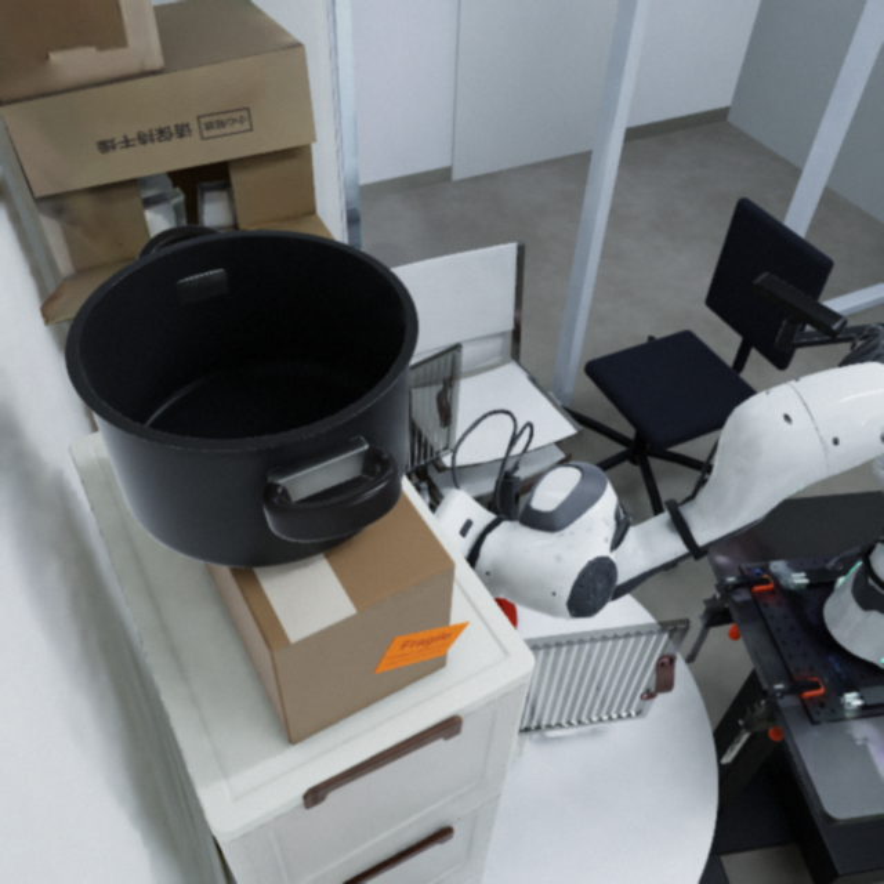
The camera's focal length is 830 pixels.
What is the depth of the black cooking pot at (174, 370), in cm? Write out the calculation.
True size ≈ 26.7 cm
Edge pixels: (226, 565), (249, 230)
Size in pixels = √((249 − 226)² + (565 − 230)²) = 336 px
Depth = focal length × true size ÷ size in pixels = 830 × 26.7 ÷ 336 = 66.0 cm
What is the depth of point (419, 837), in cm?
88.4
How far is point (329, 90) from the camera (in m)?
1.918
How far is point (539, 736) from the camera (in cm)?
151.6
